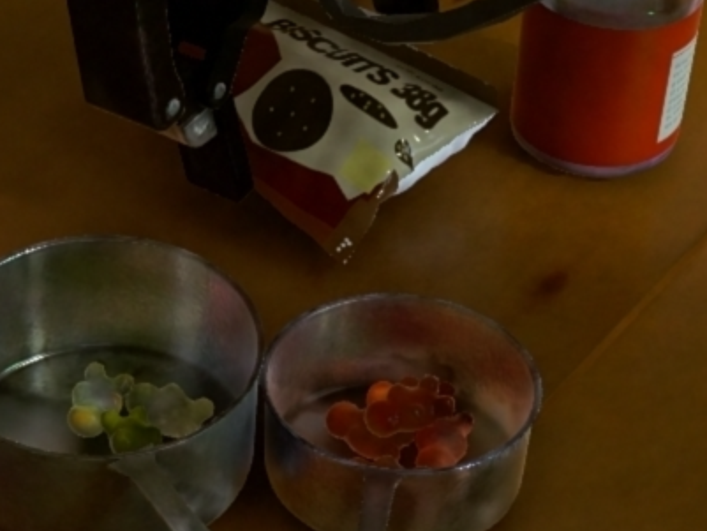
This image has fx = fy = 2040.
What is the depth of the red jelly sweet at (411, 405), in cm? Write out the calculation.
Real size: about 2.3 cm
Opposite edges: (365, 418), (449, 395)
Apparent size = sqrt((449 - 365)^2 + (418 - 395)^2) = 87 px
Depth = focal length * real size / apparent size = 2040 * 2.3 / 87 = 53.9 cm
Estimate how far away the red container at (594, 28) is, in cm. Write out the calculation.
Real size: about 5.2 cm
Opposite edges: (522, 16), (694, 45)
Apparent size = sqrt((694 - 522)^2 + (45 - 16)^2) = 174 px
Depth = focal length * real size / apparent size = 2040 * 5.2 / 174 = 61.0 cm
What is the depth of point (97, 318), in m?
0.569
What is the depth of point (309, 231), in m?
0.601
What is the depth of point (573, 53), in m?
0.610
